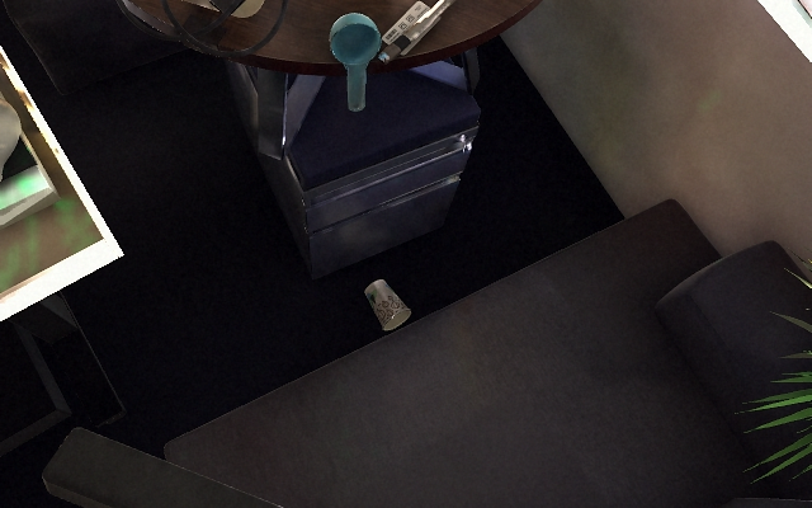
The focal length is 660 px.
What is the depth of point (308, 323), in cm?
173.0
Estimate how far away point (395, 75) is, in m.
1.310
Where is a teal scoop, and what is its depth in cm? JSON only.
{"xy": [360, 37], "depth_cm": 80.0}
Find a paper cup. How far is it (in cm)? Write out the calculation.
Position in the image: (386, 301)
Edge pixels: (377, 280), (399, 325)
Apparent span = sqrt((399 - 377)^2 + (325 - 280)^2) = 50 px
Real span: about 13.5 cm
Distance = focal length * real span / apparent span = 660 * 13.5 / 50 = 178.2 cm
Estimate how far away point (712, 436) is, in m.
1.320
